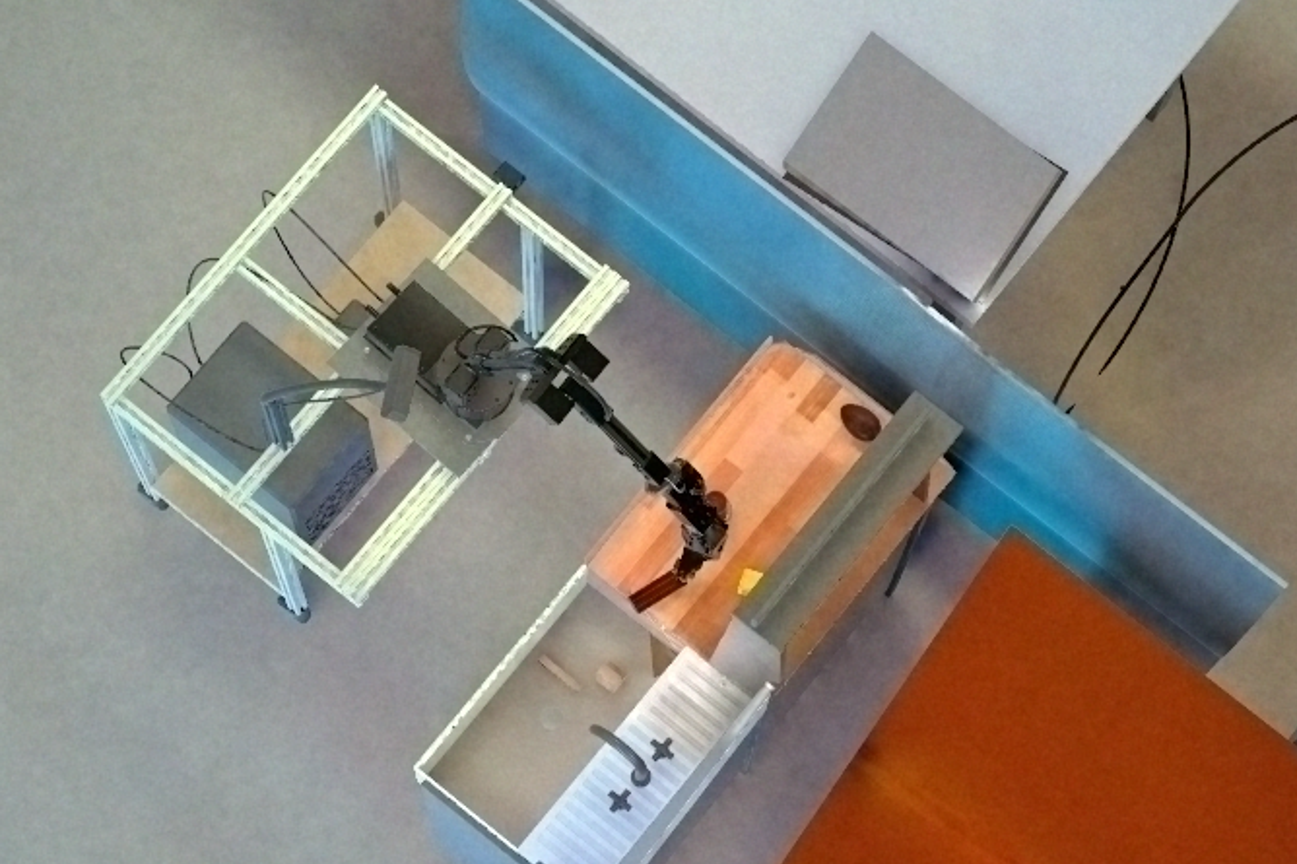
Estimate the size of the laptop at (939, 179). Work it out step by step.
Real size ≈ 30.9 cm
Endpoints: (823, 102), (1025, 236)
Size in pixels = √((1025 − 823)² + (236 − 102)²) = 242 px
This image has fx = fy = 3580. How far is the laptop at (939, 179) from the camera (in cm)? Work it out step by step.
Depth = focal length × real size / size in pixels = 3580 × 30.9 / 242 = 457.1 cm
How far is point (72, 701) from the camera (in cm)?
503.8
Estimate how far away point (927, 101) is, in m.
4.56
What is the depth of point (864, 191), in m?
4.53
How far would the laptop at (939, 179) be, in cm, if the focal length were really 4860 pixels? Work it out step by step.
Depth = focal length × real size / size in pixels = 4860 × 30.9 / 242 = 620.6 cm
